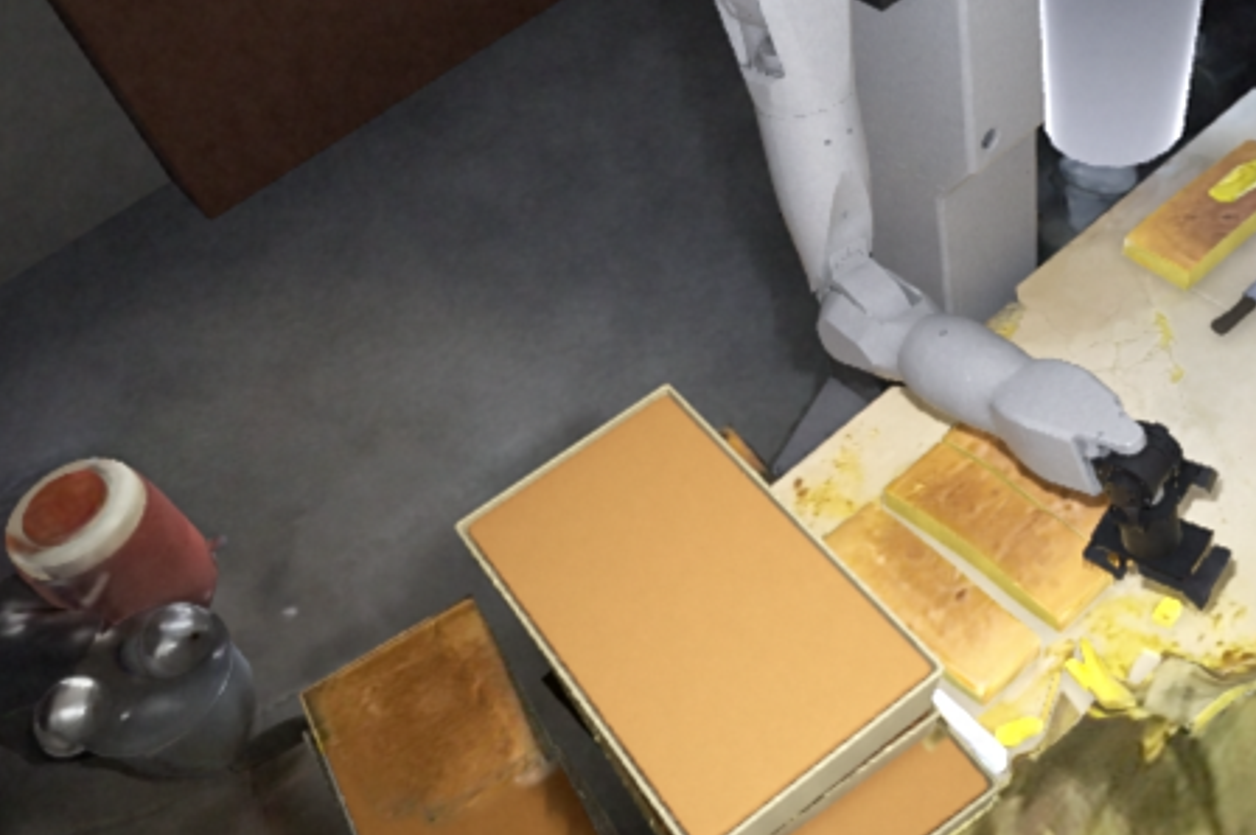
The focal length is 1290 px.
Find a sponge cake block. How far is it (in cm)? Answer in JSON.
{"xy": [988, 514], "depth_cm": 150.7}
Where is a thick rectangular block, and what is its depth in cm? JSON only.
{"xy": [1201, 225], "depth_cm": 172.4}
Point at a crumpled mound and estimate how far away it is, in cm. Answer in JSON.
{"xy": [1240, 766], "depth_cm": 125.4}
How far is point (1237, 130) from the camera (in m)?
1.89
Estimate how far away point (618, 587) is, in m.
1.26
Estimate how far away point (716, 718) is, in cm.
115.0
